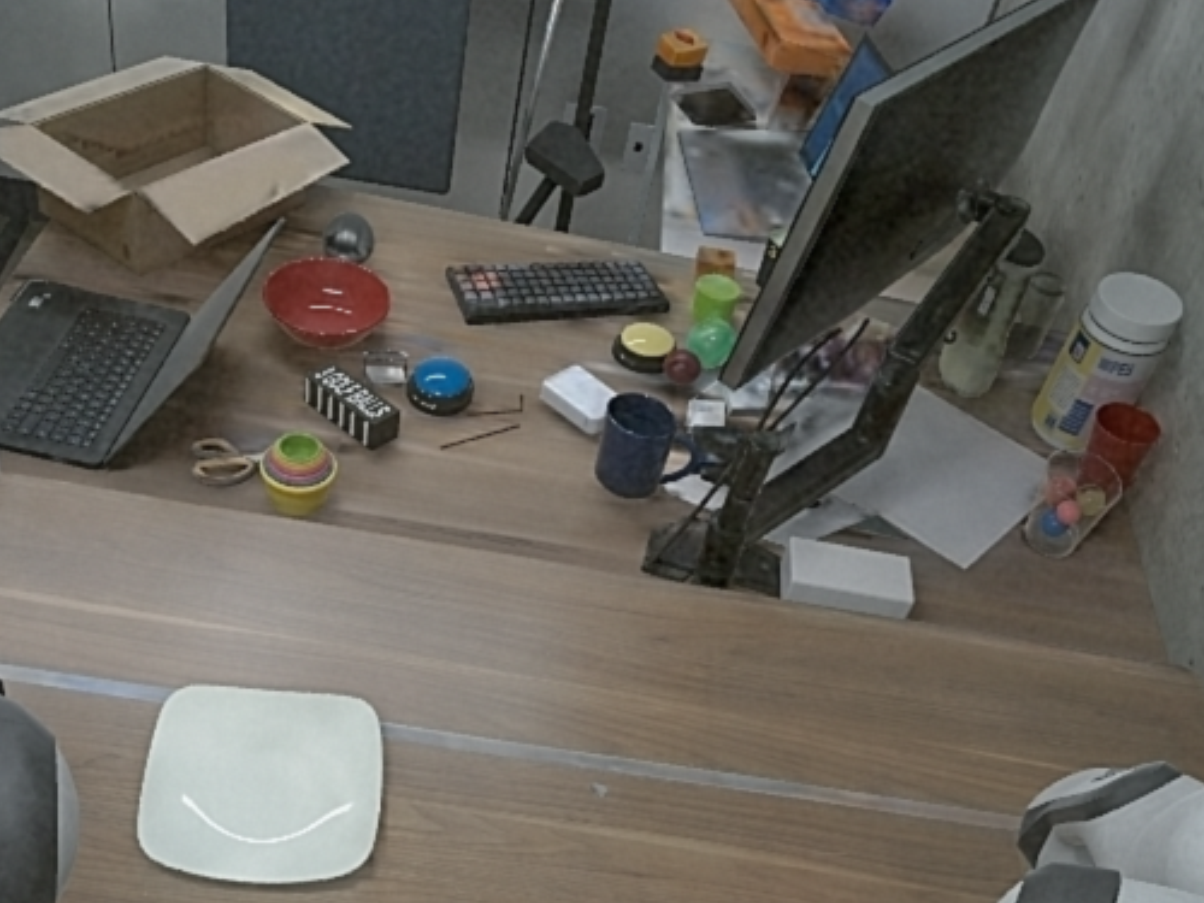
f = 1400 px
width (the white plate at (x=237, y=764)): 0.21 metres.
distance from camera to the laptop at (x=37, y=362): 1.71 metres.
